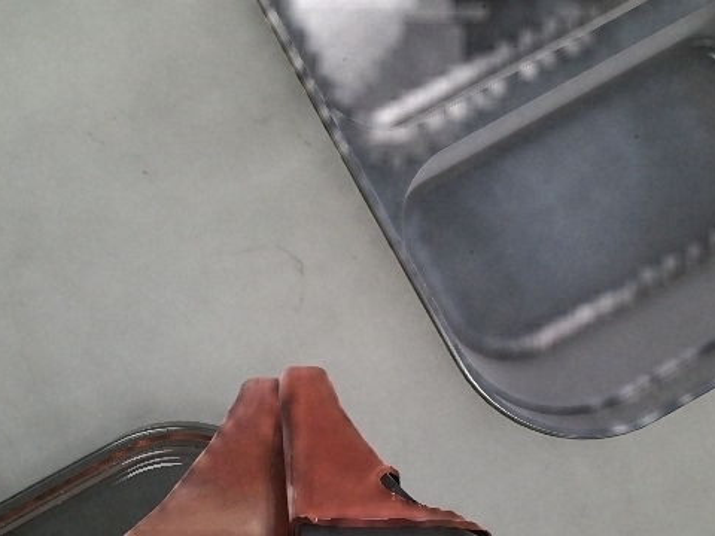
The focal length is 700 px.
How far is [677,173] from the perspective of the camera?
0.233 meters

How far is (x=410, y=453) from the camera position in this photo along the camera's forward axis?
231 millimetres

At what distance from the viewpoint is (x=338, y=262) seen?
226 mm

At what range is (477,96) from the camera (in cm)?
17.7

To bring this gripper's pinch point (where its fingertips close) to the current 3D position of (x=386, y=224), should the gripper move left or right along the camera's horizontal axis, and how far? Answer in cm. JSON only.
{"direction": "right", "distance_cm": 2.0}

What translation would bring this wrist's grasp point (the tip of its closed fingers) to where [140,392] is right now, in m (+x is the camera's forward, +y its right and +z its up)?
(0.098, -0.056, -0.013)

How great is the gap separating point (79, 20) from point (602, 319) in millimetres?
191

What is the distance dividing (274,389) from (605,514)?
6.74 inches

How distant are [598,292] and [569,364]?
3.4 centimetres

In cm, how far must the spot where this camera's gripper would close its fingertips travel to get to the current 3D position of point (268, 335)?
10.2

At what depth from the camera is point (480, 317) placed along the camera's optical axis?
0.229 metres

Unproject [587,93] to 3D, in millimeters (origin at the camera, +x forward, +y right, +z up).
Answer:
(226, 74, 56)

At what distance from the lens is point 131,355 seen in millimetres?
221

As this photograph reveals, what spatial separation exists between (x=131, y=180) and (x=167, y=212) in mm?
15

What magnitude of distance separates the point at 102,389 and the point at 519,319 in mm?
137

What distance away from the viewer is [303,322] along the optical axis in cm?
22.6

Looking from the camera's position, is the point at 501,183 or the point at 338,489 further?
the point at 501,183

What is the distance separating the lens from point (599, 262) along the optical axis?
0.760 ft

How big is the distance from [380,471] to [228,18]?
17.7 centimetres

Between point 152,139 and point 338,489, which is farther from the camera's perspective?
point 152,139

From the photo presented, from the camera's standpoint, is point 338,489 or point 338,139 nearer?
point 338,489

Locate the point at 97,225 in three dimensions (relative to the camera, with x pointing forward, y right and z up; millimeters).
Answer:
(218, -82, 13)

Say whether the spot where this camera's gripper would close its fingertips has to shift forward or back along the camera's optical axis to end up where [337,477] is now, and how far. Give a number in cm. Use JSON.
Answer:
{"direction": "back", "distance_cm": 4.2}

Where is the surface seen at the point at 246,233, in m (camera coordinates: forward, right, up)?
(0.223, -0.036, 0.011)

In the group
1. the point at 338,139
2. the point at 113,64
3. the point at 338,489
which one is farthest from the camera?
the point at 113,64

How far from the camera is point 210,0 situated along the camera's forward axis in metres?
0.219

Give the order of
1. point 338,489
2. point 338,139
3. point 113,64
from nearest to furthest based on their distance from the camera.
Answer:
point 338,489
point 338,139
point 113,64
